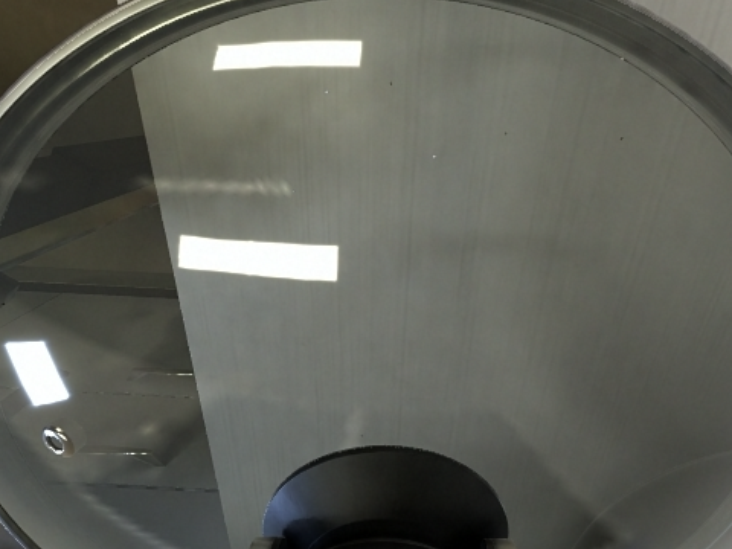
How far away does the glass lid at pixel x=536, y=218 sit from the point where this was shot? Answer in millimetres. Format: JSON
Answer:
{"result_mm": 76}
How far away does the point at x=417, y=545 sit from the point where this was shot? Answer in millimetres. Format: JSON
Answer:
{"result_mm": 78}
How far away does the point at x=362, y=465 sit from the point where this was shot? Answer in millimetres. Format: JSON
Answer:
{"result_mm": 88}
How far away does the point at x=321, y=537 sit from the point where this was shot? Answer in millimetres. Format: JSON
Answer:
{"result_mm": 89}
How far away does the point at x=385, y=526 sit from the point where this was shot? Answer in millimetres. Format: JSON
Answer:
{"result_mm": 85}
How far away does the point at x=151, y=3 sit from the point where this was shot? Answer in millimetres. Format: JSON
Answer:
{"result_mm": 78}
I want the one farther from the camera, the point at x=49, y=32 or the point at x=354, y=499. Format: JSON
Answer:
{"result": "point at x=49, y=32"}
